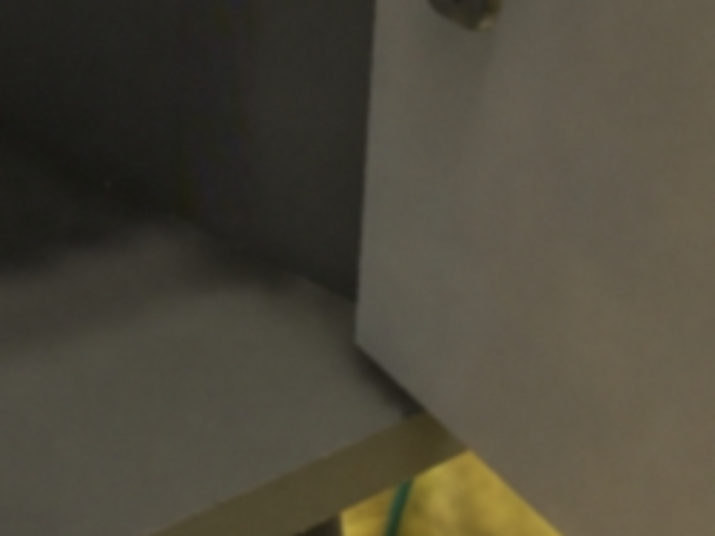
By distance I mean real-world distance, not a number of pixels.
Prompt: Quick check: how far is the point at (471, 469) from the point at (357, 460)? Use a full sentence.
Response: The vector from the point at (471, 469) to the point at (357, 460) has a length of 0.121 m.

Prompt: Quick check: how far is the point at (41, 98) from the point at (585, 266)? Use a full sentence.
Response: The vector from the point at (41, 98) to the point at (585, 266) has a length of 0.198 m.

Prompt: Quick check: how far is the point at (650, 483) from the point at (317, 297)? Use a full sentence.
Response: The vector from the point at (650, 483) to the point at (317, 297) has a length of 0.122 m.

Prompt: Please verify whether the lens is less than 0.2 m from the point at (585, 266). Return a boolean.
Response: false

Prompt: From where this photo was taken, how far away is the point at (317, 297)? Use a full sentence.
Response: The camera sees the point at (317, 297) at a depth of 0.350 m.

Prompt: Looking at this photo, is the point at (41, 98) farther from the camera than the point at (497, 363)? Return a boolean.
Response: true

